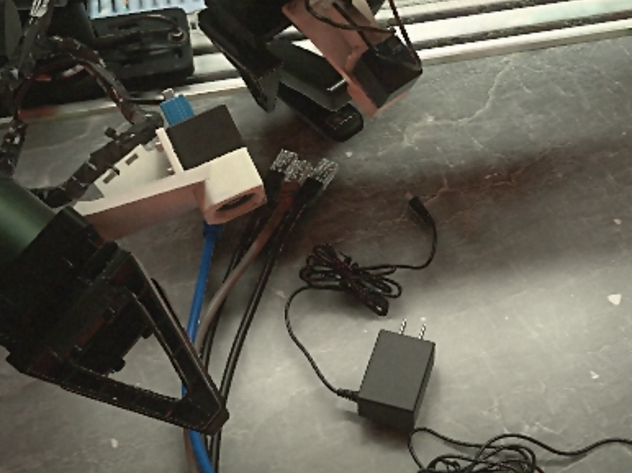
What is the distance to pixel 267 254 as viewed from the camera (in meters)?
0.69

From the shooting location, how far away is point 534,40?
79.7 centimetres

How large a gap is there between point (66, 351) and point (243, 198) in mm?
113

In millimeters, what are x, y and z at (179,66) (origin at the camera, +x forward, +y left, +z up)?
(779, 101, 127)

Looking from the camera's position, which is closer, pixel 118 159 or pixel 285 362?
pixel 118 159

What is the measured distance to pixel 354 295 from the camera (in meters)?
0.66

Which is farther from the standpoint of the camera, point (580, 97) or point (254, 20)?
point (580, 97)

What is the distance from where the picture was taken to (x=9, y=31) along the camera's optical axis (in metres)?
0.51

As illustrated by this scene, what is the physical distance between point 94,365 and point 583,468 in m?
0.29

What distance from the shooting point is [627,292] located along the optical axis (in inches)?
25.82

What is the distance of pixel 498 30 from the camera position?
31.74 inches

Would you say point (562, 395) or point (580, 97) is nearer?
point (562, 395)

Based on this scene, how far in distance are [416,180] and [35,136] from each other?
0.28m

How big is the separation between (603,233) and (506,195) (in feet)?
0.24

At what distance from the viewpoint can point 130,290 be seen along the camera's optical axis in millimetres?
459

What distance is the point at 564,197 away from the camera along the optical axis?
70.5 cm

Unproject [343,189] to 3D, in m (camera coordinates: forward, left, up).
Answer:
(0.722, -0.019, 0.033)
